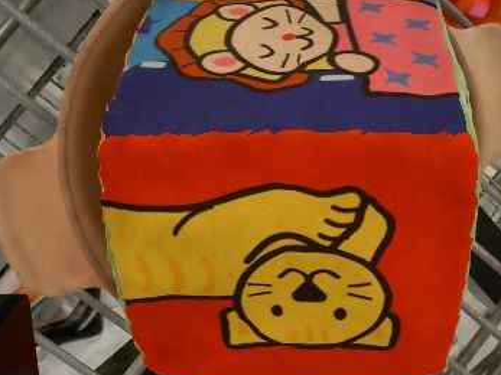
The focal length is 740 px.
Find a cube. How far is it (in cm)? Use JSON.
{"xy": [293, 123], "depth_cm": 14.7}
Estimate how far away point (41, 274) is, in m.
0.195
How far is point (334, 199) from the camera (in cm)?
15.4
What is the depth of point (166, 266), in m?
0.164
